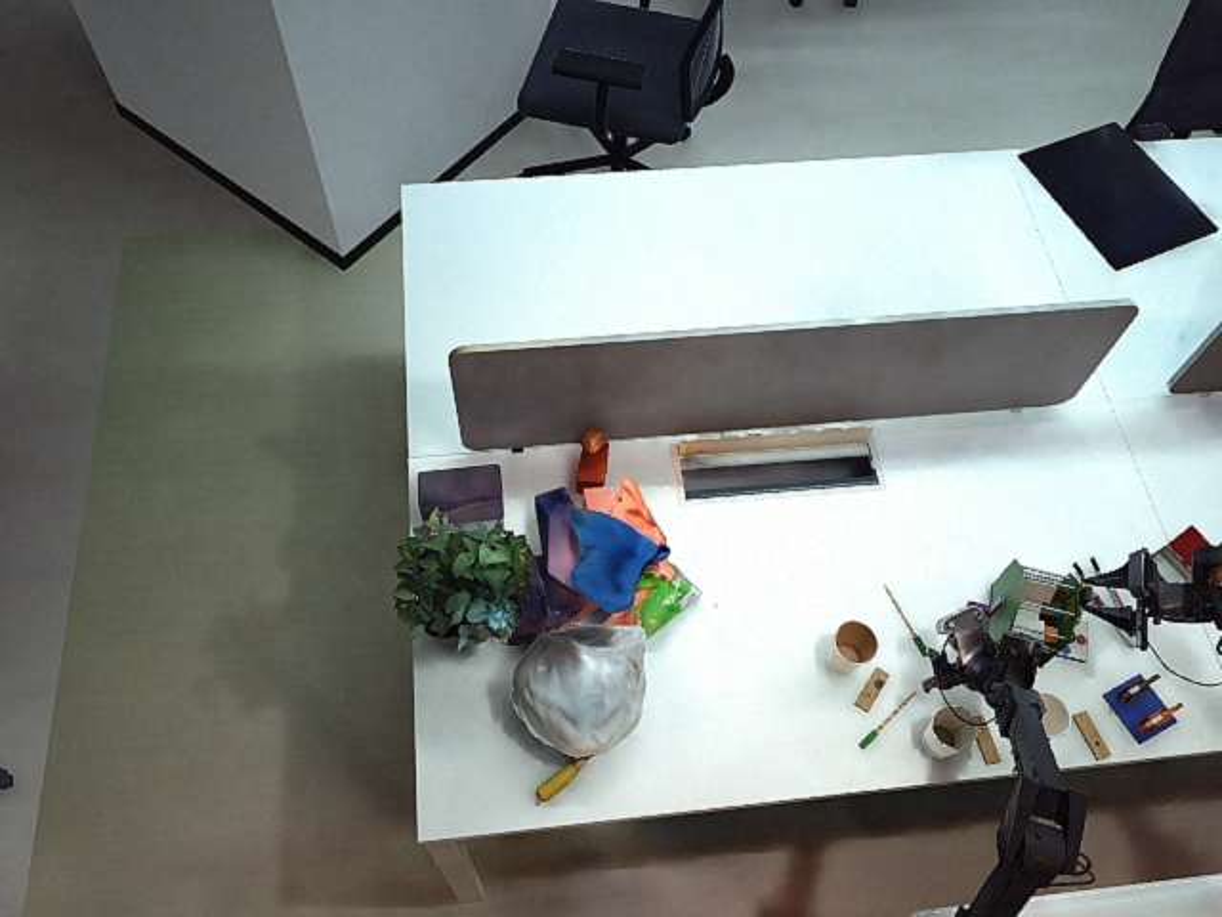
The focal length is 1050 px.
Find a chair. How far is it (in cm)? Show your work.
Location: (648, 62)
Edge pixels: (521, 88), (728, 88)
Span in the image = 728 - 521 = 207 px
Real span ≈ 58.3 cm
Distance = focal length * real span / span in the image = 1050 * 58.3 / 207 = 295.7 cm
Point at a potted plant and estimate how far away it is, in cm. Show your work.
Location: (463, 583)
Edge pixels: (395, 570), (528, 593)
Span in the image = sqrt((528 - 395)^2 + (593 - 570)^2) = 135 px
Real span ≈ 21.2 cm
Distance = focal length * real span / span in the image = 1050 * 21.2 / 135 = 164.9 cm
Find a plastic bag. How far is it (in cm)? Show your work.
Location: (554, 698)
Edge pixels: (511, 693), (646, 688)
Span in the image = sqrt((646 - 511)^2 + (693 - 688)^2) = 135 px
Real span ≈ 21.5 cm
Distance = focal length * real span / span in the image = 1050 * 21.5 / 135 = 167.2 cm
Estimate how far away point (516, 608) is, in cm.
164.4
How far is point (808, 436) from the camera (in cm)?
201.9
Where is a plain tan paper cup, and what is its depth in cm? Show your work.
Location: (848, 637)
Edge pixels: (846, 675), (862, 622)
Span in the image = sqrt((862 - 846)^2 + (675 - 622)^2) = 55 px
Real span ≈ 9.7 cm
Distance = focal length * real span / span in the image = 1050 * 9.7 / 55 = 185.2 cm
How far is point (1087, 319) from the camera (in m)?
1.84
